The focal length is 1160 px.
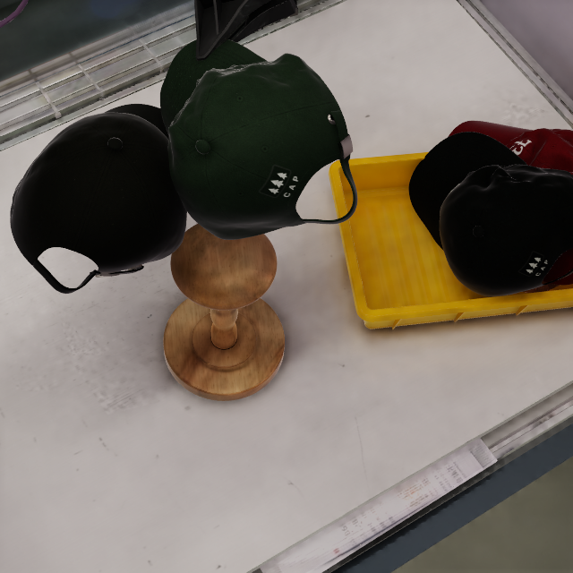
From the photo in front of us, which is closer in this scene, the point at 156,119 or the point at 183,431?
the point at 156,119

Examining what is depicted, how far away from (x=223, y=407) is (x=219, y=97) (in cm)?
49.0

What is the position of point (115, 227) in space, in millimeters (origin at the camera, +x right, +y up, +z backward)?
(-165, 56, -1121)

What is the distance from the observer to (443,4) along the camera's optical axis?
1.834 m

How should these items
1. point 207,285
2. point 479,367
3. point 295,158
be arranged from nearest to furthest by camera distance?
point 295,158 → point 207,285 → point 479,367

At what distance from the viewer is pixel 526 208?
4.676 feet

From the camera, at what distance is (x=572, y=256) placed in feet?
4.894

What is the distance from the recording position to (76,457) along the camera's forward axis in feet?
4.684

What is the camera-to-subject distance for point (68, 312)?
1.528m

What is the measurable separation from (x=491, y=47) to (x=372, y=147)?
27.5 cm

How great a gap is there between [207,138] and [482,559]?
1326 millimetres

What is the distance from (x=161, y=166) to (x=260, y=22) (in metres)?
0.227

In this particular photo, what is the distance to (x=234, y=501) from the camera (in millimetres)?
1409

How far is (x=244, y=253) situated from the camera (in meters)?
1.319

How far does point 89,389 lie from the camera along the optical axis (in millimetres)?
1474

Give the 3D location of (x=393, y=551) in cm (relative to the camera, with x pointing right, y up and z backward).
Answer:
(13.4, -33.2, -146.0)

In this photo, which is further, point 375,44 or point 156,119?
point 375,44
